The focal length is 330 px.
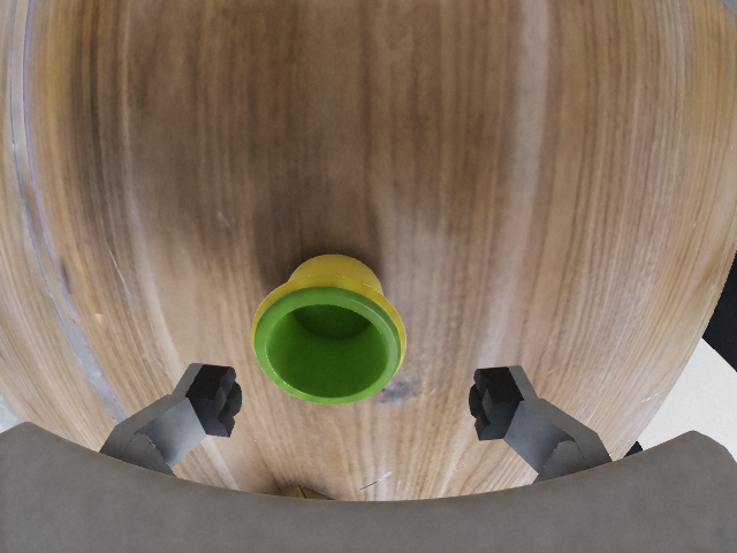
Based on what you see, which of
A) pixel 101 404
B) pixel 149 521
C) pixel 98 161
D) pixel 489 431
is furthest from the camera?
pixel 101 404

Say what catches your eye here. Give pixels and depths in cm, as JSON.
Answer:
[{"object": "small green cup", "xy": [295, 339], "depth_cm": 13.4}, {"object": "small yellow plastic stacking cup", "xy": [323, 272], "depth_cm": 11.5}]

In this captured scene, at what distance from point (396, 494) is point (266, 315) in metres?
0.217

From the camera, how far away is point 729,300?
25.7cm

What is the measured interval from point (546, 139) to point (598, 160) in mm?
30

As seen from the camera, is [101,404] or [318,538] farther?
[101,404]

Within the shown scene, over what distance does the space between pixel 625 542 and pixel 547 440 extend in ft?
0.132

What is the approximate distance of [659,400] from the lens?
200 mm

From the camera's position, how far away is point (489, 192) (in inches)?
4.87

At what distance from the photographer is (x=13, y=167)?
0.103 metres

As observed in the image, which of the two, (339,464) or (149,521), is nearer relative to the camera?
(149,521)

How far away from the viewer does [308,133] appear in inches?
4.43

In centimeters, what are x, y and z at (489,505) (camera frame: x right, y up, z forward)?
(2.2, -4.1, 4.6)

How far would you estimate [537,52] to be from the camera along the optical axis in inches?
3.81

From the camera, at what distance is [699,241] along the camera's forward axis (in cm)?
13.3

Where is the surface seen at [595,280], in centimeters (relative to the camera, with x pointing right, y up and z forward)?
(11.8, -0.2, 14.3)

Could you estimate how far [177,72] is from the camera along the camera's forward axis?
0.098m

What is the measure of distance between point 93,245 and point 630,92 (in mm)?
273
